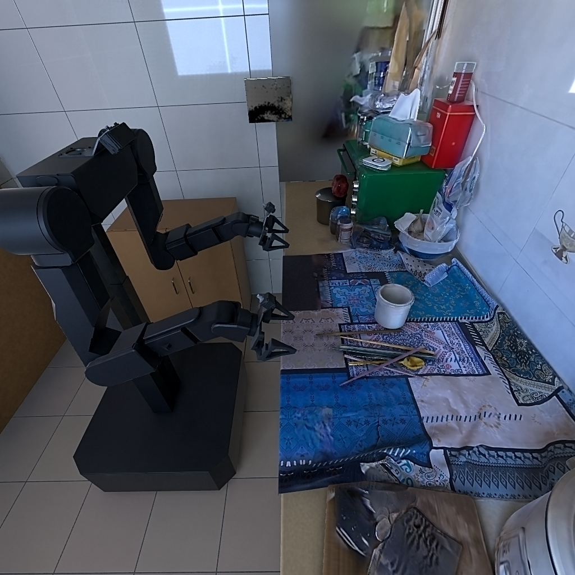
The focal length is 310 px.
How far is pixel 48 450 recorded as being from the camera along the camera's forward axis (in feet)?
4.757

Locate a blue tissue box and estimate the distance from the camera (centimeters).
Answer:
(396, 138), 105.7 centimeters

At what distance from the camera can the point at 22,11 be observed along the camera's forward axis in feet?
4.018

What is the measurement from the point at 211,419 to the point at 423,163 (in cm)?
130.8

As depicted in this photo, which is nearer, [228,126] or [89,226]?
[89,226]

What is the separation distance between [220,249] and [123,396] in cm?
81.0

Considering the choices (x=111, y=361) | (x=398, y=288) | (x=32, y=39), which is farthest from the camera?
(x=32, y=39)

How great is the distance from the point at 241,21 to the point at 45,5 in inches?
30.45

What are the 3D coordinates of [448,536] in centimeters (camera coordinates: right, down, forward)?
(26.0, 40.3, 49.5)

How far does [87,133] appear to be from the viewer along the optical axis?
1.521 m

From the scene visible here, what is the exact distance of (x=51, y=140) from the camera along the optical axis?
1540 mm

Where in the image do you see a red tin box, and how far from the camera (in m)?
(451, 148), 1.022 m

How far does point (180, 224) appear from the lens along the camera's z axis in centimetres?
151.5

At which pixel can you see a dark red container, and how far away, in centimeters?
[457, 84], 95.3 centimeters

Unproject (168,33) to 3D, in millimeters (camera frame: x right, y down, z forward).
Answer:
(-496, -1053, 1271)

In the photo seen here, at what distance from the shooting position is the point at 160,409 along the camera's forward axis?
1.287 meters

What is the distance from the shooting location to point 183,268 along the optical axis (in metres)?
1.632

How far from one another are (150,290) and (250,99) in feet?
3.679

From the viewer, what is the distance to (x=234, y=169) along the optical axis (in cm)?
163.7

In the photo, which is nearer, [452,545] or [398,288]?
[452,545]
